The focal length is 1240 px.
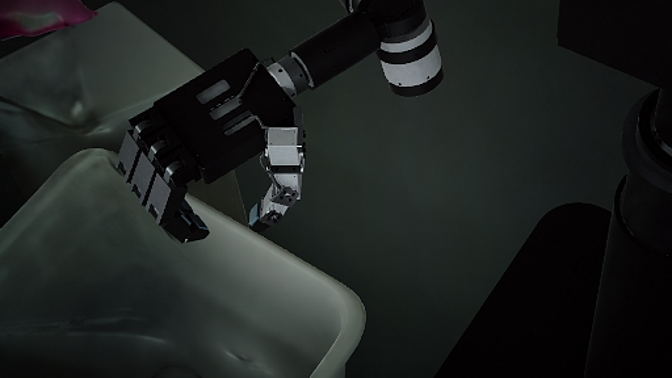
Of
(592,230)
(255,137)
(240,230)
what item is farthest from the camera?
(592,230)

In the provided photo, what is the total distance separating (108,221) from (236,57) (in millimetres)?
913

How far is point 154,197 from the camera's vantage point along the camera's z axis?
1291 millimetres

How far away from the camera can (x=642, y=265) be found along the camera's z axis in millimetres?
1500

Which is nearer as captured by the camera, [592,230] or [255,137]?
[255,137]

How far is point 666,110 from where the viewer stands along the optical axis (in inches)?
52.08

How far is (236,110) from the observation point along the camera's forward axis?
4.239 ft

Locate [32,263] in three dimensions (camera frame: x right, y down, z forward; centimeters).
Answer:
(-50.6, 12.3, 206.4)

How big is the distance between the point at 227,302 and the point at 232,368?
0.767 feet

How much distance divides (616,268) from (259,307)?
28.56 inches

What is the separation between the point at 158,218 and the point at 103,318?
103.7 centimetres

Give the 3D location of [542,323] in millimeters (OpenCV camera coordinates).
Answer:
(338, 220, 2029)

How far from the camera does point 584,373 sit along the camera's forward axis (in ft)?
6.208

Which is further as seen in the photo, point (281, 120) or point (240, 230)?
point (240, 230)

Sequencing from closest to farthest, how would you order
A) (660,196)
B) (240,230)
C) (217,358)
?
(660,196) → (240,230) → (217,358)

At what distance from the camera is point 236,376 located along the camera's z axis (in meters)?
2.360

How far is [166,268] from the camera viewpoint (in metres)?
2.223

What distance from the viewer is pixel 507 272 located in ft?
6.857

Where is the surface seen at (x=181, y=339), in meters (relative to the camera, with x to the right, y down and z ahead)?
(-0.299, 0.291, 2.403)

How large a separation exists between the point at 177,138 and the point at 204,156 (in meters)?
0.035

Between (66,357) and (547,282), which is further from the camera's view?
(66,357)

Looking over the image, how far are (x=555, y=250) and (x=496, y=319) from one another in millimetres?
169

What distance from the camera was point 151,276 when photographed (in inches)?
89.63
